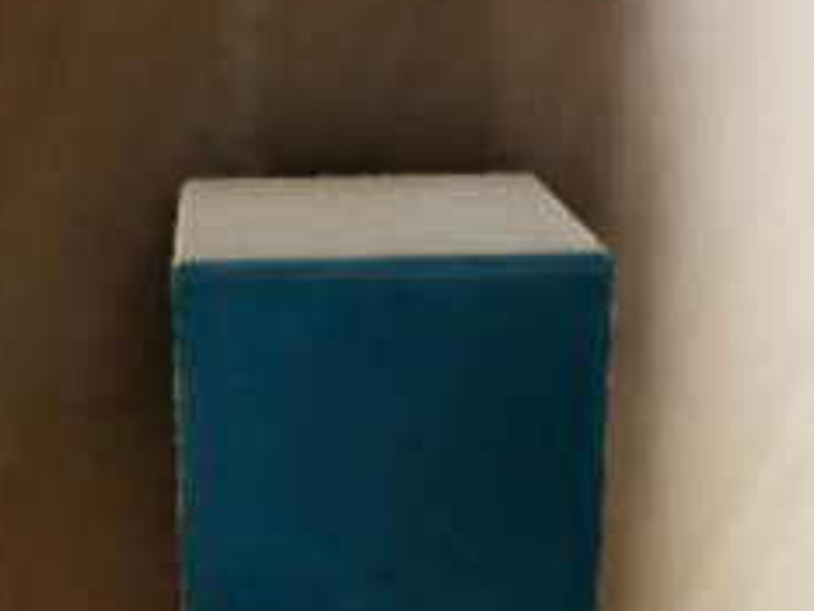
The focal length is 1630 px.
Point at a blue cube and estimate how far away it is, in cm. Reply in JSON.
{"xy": [476, 315], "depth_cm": 10.9}
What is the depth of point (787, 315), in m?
0.141
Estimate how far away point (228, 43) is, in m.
0.134
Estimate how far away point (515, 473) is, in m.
0.112
